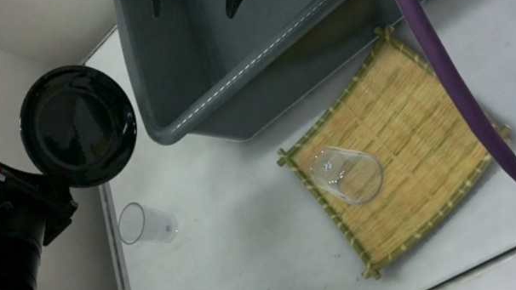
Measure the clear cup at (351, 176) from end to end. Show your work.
Actual size: about 9.1 cm
Edge pixels: (310, 166), (382, 184)
Size in pixels = sqrt((382 - 310)^2 + (184 - 166)^2) = 74 px
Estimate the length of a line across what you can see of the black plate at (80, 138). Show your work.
Actual size: about 15.2 cm
Edge pixels: (23, 99), (133, 152)
Size in pixels = sqrt((133 - 23)^2 + (152 - 99)^2) = 122 px
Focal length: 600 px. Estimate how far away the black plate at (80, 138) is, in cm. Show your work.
Distance from the camera = focal length * actual size / size in pixels = 600 * 15.2 / 122 = 74.8 cm
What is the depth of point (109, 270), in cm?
108.1
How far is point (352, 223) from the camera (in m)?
0.72
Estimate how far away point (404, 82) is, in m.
0.71
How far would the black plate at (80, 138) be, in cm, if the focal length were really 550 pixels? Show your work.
Distance from the camera = focal length * actual size / size in pixels = 550 * 15.2 / 122 = 68.5 cm
